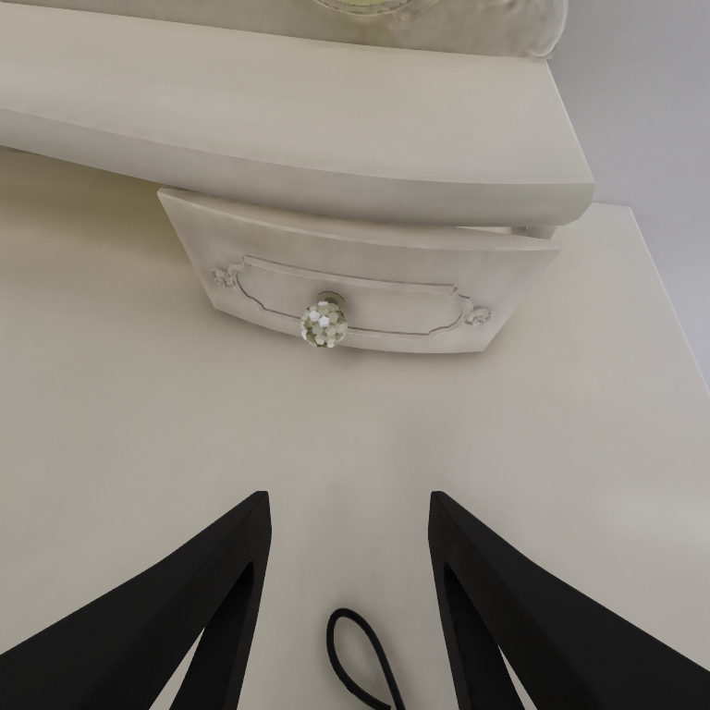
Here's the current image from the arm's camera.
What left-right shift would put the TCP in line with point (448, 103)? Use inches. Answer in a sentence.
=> Taken left-right from the claw, point (448, 103) is located 1.7in right.
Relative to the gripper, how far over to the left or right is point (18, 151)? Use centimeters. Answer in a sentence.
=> The left/right gap between the gripper fingers and point (18, 151) measures 30.5cm left.
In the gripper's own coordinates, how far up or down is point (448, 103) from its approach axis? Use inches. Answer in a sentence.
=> The up/down move of the end effector in its own frame that lines it up with point (448, 103) is 4.9in up.
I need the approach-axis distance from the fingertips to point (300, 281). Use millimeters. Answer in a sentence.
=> Projected onto the approach axis, the distance from the fingertips to point (300, 281) comes to 92mm.
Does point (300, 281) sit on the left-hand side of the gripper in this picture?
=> yes
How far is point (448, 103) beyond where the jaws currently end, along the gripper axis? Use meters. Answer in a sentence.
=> The gripper's remaining advance to be level with point (448, 103) is 0.113m.
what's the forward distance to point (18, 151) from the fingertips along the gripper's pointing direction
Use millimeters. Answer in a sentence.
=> The axial distance from the jaws to point (18, 151) is 287mm.
